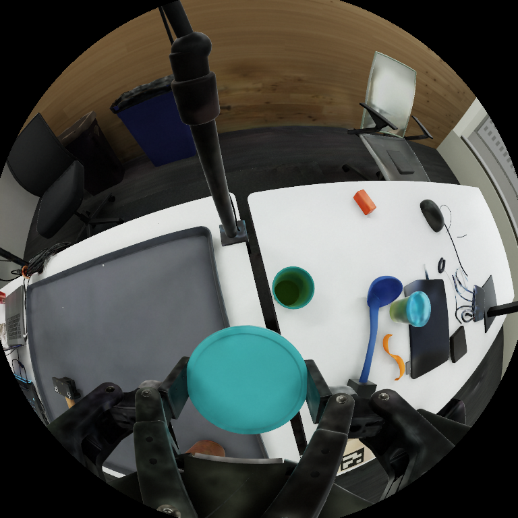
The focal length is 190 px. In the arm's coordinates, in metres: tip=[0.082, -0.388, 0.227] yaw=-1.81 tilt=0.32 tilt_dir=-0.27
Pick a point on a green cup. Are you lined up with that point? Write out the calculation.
Green cup: at (287, 291)
Going straight down, the gripper lands at: (253, 334)
Error right in the image ≈ 0.065 m
Error up in the image ≈ 0.082 m
Image right, in the arm's axes = (cos(yaw), sin(yaw)) = (cos(-1.81), sin(-1.81)) = (-0.237, -0.972)
Image up, in the arm's axes = (-sin(yaw), cos(yaw)) = (0.972, -0.237)
Move = error right × image right + error up × image up = 0.065 × (-0.237, -0.972) + 0.082 × (0.972, -0.237) = (0.064, -0.083) m
Target = tip + move = (0.082, -0.388) + (0.064, -0.083) = (0.146, -0.471) m
Distance to move = √(0.064² + (-0.083)²) = 0.105 m
Lined up (within 0.02 m)? 0.105 ≥ 0.02, so no
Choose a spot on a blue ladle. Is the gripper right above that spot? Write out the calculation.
Blue ladle: at (384, 292)
Going straight down, the gripper lands at: (253, 334)
Error right in the image ≈ 0.274 m
Error up in the image ≈ 0.067 m
Image right, in the arm's axes = (cos(yaw), sin(yaw)) = (cos(-1.81), sin(-1.81)) = (-0.237, -0.972)
Image up, in the arm's axes = (-sin(yaw), cos(yaw)) = (0.972, -0.237)
Move = error right × image right + error up × image up = 0.274 × (-0.237, -0.972) + 0.067 × (0.972, -0.237) = (0.000, -0.282) m
Target = tip + move = (0.082, -0.388) + (0.000, -0.282) = (0.082, -0.670) m
Distance to move = √(0.000² + (-0.282)²) = 0.282 m
Lined up (within 0.02 m)? 0.282 ≥ 0.02, so no
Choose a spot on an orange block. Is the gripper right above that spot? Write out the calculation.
Orange block: at (365, 202)
Going straight down, the gripper lands at: (253, 334)
Error right in the image ≈ 0.267 m
Error up in the image ≈ 0.281 m
Image right, in the arm's axes = (cos(yaw), sin(yaw)) = (cos(-1.81), sin(-1.81)) = (-0.237, -0.972)
Image up, in the arm's axes = (-sin(yaw), cos(yaw)) = (0.972, -0.237)
Move = error right × image right + error up × image up = 0.267 × (-0.237, -0.972) + 0.281 × (0.972, -0.237) = (0.210, -0.326) m
Target = tip + move = (0.082, -0.388) + (0.210, -0.326) = (0.292, -0.714) m
Distance to move = √(0.210² + (-0.326)²) = 0.388 m
Lined up (within 0.02 m)? 0.388 ≥ 0.02, so no
